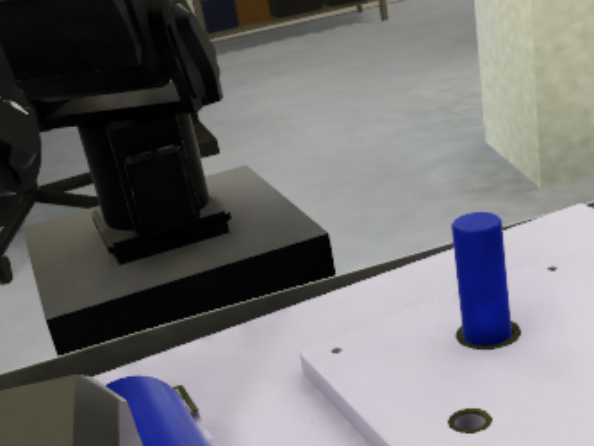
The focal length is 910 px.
Operator: Which one is more in the foreground, the spot at pixel (x=198, y=432) or the spot at pixel (x=511, y=343)?
Robot: spot at pixel (x=198, y=432)
Operator: the depth at the blue peg seen at (x=470, y=257) in mm? Just the number.
Robot: 280
Operator: Tell me how far into the scene the spot at pixel (x=31, y=6) sits, measured from the camera. In mm, please. Just the number.
Robot: 385
Operator: Say the depth of the spot at pixel (x=31, y=430). In mm, please. Just the number.
Robot: 138
Operator: From where the camera stands, is the spot at pixel (x=113, y=420) or the spot at pixel (x=514, y=339) closer?
Robot: spot at pixel (x=113, y=420)
Operator: how far away is the spot at pixel (x=86, y=322) from the camera in this shot
In mm, please. Just the number.
Robot: 418
